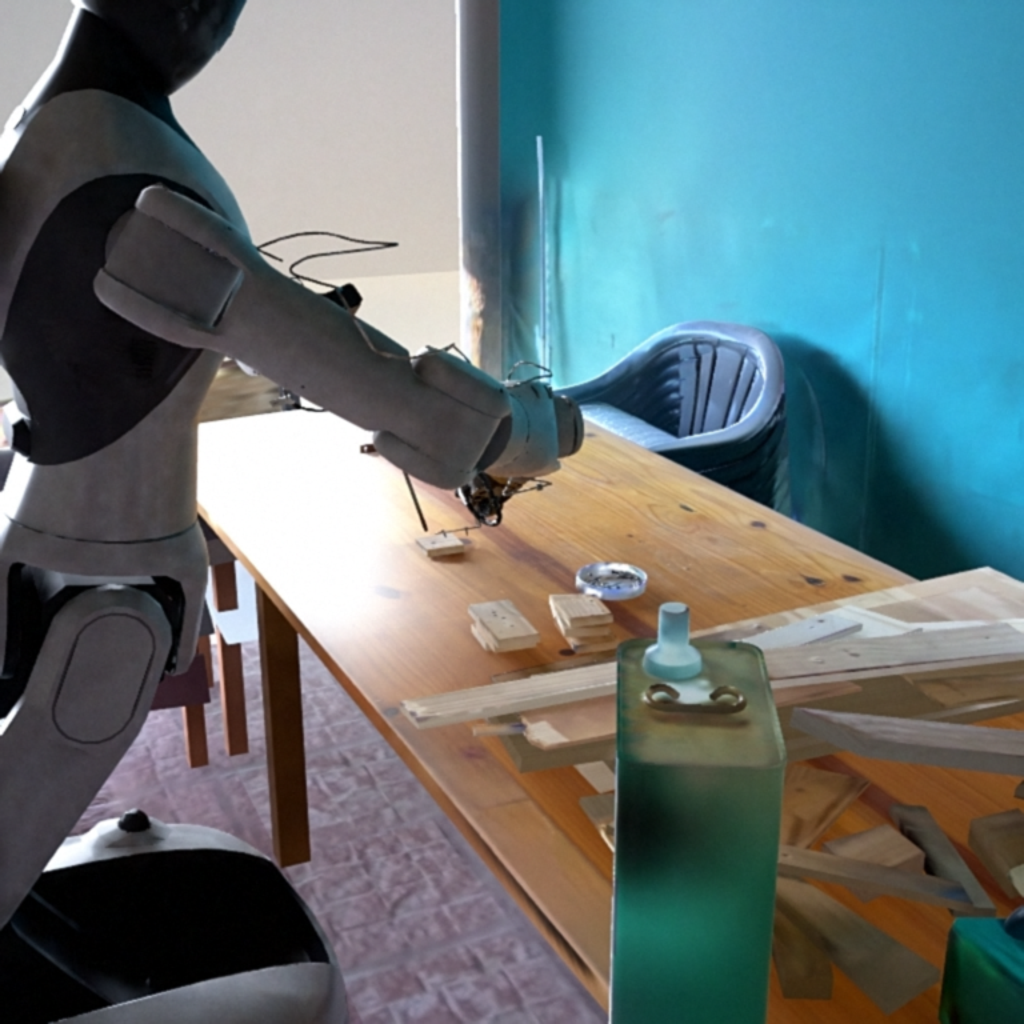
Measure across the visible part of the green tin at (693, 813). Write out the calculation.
True size ≈ 10.2 cm
Edges: (614, 812), (781, 816)
Size in pixels = √((781 - 614)² + (816 - 812)²) = 167 px
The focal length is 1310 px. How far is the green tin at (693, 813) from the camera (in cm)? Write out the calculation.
Depth = focal length × true size / size in pixels = 1310 × 10.2 / 167 = 80.0 cm
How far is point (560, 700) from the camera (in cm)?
124.7
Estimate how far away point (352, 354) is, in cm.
118.4
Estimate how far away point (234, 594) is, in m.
2.758
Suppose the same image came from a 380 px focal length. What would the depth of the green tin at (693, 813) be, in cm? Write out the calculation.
Depth = focal length × true size / size in pixels = 380 × 10.2 / 167 = 23.2 cm
